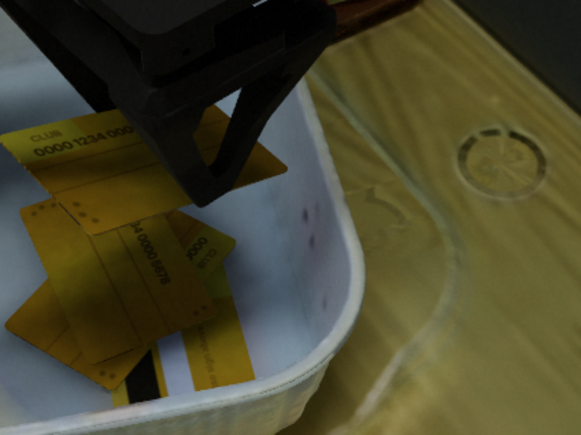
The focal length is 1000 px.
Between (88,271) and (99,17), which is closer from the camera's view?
(99,17)

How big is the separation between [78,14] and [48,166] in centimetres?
7.6

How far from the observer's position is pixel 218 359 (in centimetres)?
39.0

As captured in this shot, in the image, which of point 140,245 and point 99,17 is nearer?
point 99,17

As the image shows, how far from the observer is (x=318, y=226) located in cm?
38.2

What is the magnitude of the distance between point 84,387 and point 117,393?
0.014 metres

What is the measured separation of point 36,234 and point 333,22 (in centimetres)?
19.2

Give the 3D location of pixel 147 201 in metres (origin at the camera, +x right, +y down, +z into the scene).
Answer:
(-0.046, -0.005, 0.323)

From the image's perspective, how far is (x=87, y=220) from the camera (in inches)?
12.11

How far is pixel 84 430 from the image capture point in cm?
30.4

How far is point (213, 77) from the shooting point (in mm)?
259

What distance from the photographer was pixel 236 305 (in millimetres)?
409

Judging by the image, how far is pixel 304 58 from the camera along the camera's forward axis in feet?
0.936

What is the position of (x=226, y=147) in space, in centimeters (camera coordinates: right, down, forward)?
(-2.0, -2.3, 31.9)

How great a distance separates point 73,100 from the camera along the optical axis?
0.481 meters

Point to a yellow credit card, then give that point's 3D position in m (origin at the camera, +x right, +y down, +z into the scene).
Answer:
(58, 337), at (-0.091, 0.047, 0.391)

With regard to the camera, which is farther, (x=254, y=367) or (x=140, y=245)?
(x=140, y=245)

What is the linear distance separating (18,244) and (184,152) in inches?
6.58
